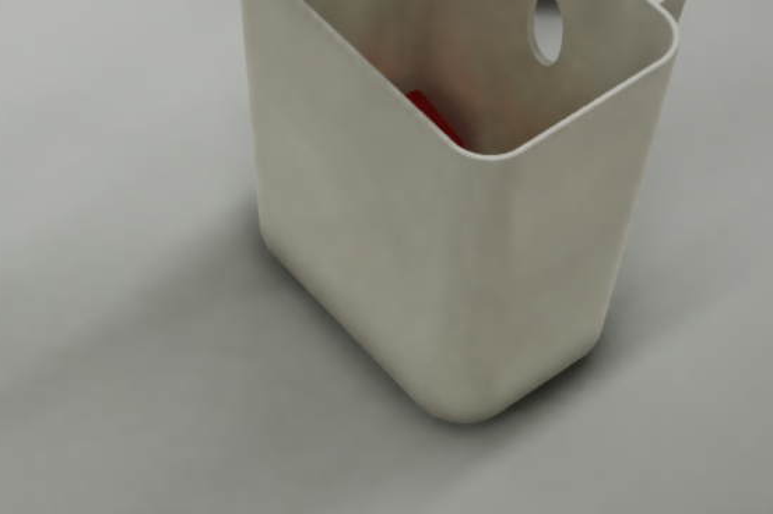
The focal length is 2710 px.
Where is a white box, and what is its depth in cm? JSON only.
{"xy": [506, 242], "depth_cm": 58.0}
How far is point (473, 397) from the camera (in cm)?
63.0
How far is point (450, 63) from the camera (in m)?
0.662
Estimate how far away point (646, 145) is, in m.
0.591
